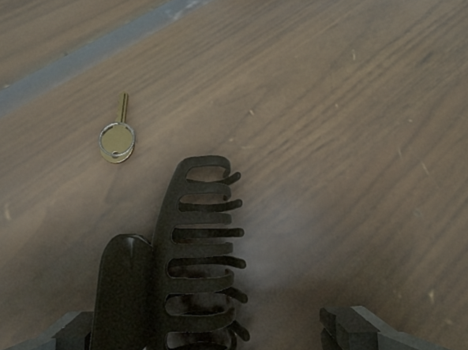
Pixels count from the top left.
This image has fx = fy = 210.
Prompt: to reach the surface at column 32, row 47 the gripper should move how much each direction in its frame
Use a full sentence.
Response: In gripper coordinates, the offset from the fingertips to the surface at column 32, row 47 is 118mm to the left, 145mm up and 45mm forward.

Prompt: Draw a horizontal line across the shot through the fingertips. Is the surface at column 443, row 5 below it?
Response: No.

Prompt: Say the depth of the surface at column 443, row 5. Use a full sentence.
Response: Looking through the camera, the surface at column 443, row 5 is about 156mm away.

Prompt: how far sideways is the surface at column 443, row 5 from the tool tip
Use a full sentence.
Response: The left/right gap between the gripper fingers and the surface at column 443, row 5 measures 168mm to the right.

